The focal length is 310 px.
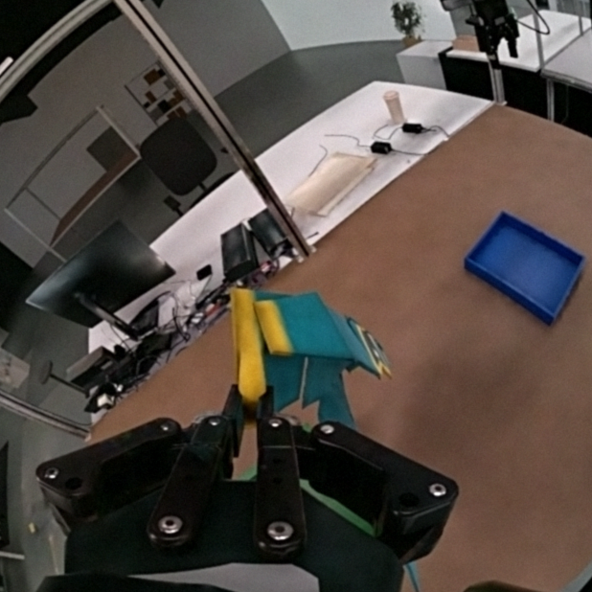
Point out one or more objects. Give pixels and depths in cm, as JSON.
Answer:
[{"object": "box", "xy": [522, 272], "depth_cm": 66.9}, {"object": "screen", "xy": [88, 290], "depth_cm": 109.9}]

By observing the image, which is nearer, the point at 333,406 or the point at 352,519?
the point at 333,406

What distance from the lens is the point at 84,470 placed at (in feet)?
0.224

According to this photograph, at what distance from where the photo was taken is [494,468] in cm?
48.0

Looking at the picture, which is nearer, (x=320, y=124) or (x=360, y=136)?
(x=360, y=136)

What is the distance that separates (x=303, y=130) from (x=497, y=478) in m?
1.813

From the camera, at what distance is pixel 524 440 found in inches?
18.91

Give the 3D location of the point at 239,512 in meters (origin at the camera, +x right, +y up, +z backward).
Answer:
(-0.014, -0.057, -0.067)

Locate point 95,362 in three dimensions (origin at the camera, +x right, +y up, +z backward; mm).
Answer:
(-823, -280, -1075)

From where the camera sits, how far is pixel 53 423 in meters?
0.870

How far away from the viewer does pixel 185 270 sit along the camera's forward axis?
4.385 feet

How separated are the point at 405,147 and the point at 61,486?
1.407 metres

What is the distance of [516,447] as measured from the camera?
48.0 cm

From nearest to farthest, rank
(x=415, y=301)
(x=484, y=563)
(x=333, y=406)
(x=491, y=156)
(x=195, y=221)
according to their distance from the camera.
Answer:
(x=333, y=406) < (x=484, y=563) < (x=415, y=301) < (x=491, y=156) < (x=195, y=221)

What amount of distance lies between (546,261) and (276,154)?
1410 millimetres

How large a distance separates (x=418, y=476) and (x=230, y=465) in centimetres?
7.4

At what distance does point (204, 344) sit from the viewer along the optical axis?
40.11 inches

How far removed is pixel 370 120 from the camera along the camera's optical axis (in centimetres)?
140.8
